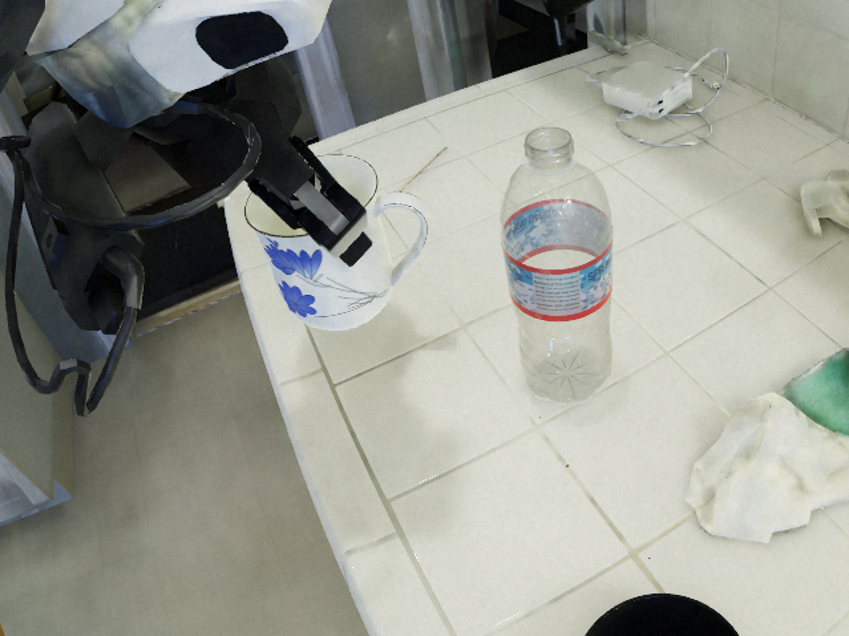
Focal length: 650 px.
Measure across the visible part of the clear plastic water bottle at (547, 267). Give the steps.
True span ≈ 6.2 cm
Endpoints: (504, 270), (613, 263)
Span in pixels = sqrt((613 - 504)^2 + (270 - 263)^2) = 109 px
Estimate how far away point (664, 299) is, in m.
0.490
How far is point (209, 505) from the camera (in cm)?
138.5
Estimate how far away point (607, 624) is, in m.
0.273
